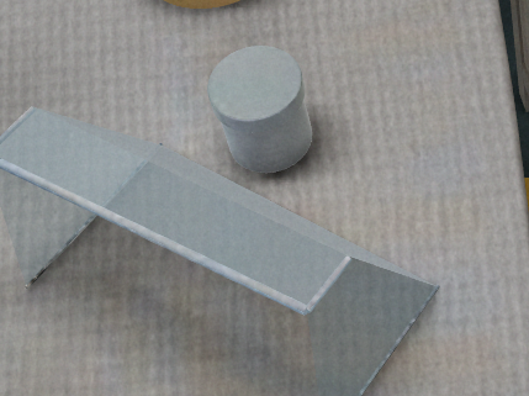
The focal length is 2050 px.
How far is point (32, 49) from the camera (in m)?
1.172
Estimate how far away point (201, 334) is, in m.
1.047
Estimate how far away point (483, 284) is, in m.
1.043
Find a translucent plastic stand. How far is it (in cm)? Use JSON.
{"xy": [226, 217], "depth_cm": 95.9}
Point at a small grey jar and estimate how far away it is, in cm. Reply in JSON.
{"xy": [269, 159], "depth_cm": 108.9}
